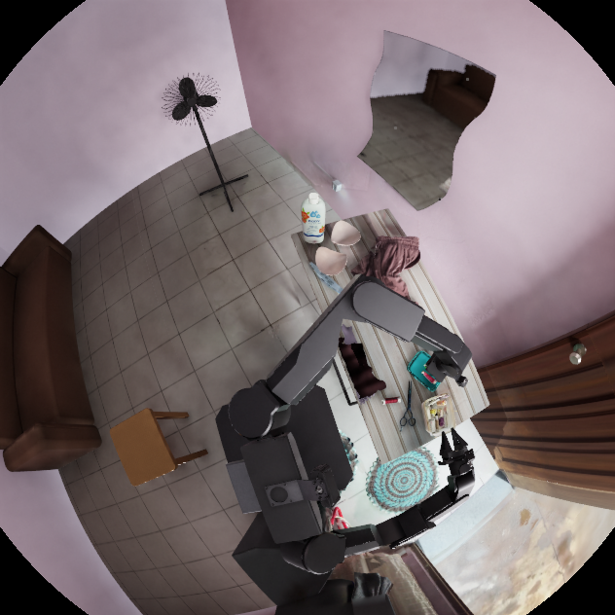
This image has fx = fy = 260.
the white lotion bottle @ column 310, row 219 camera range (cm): 85
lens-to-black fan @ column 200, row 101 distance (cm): 127
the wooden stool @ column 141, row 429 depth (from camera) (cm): 102
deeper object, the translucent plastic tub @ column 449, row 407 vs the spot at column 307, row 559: translucent plastic tub @ column 449, row 407
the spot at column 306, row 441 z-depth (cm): 118
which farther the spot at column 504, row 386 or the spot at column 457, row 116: spot at column 504, row 386
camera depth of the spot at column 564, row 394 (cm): 60
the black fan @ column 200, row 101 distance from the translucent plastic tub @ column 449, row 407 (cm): 214
